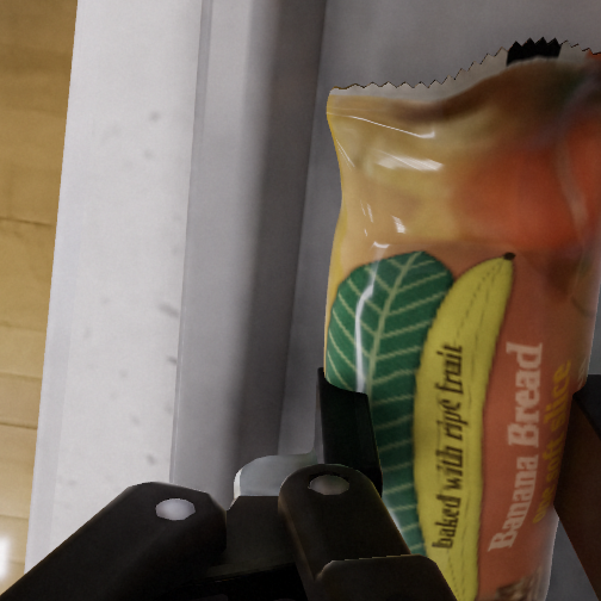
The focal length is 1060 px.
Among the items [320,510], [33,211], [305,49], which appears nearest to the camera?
[320,510]

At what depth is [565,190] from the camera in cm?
14.9

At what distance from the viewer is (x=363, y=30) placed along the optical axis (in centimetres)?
18.3

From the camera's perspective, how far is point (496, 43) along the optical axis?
18.4 centimetres

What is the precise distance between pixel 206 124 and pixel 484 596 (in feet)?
0.29

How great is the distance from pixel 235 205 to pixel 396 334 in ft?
0.13

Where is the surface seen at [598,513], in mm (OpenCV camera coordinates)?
(41, 29, 148)

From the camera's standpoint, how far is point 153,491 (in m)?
0.12

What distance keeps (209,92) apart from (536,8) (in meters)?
0.06

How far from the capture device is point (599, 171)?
0.501 feet

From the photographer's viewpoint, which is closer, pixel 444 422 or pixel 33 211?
pixel 444 422

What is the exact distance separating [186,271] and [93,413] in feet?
0.15

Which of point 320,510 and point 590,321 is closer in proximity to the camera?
point 320,510

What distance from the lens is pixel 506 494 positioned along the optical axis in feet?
0.54

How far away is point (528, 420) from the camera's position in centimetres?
15.8

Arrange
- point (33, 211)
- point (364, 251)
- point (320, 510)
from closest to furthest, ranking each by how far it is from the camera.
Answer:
point (320, 510) < point (364, 251) < point (33, 211)

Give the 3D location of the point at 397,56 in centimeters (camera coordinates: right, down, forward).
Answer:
(1.7, -4.2, 18.5)

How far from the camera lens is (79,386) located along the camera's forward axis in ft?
0.68

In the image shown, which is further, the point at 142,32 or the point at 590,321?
the point at 142,32

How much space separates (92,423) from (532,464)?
0.09m

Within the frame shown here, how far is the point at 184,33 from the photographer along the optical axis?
0.610ft

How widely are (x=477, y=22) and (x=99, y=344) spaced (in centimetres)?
9.2

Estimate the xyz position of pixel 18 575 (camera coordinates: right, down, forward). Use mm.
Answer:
(-328, 320, 1219)
